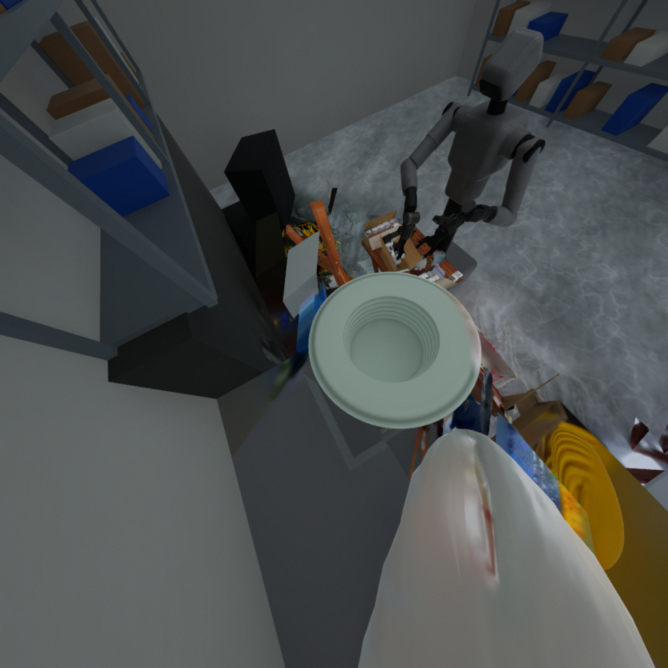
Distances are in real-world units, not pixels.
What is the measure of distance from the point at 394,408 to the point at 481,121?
1329 mm

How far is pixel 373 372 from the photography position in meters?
0.79

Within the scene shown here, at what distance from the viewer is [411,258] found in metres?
1.29

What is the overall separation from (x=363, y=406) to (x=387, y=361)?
0.27 meters

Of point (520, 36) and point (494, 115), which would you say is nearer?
point (520, 36)

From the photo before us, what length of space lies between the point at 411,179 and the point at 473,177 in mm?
308

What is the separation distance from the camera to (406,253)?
4.350 feet

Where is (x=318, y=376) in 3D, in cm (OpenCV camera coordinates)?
(-5.3, 13.9, 67.0)

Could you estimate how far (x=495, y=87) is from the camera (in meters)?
0.80

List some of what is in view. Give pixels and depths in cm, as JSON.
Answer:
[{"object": "grey angular panel", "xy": [306, 257], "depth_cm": 121.3}]

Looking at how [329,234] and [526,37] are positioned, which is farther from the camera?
[329,234]

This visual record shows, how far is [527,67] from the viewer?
0.76 m

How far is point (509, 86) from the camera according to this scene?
2.579ft

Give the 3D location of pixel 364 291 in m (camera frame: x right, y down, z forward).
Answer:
(0.116, -0.160, 0.756)

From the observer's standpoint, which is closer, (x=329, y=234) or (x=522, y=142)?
(x=522, y=142)

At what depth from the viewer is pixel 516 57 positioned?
0.74m

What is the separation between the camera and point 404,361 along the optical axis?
79.4 centimetres

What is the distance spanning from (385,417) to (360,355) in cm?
29.0
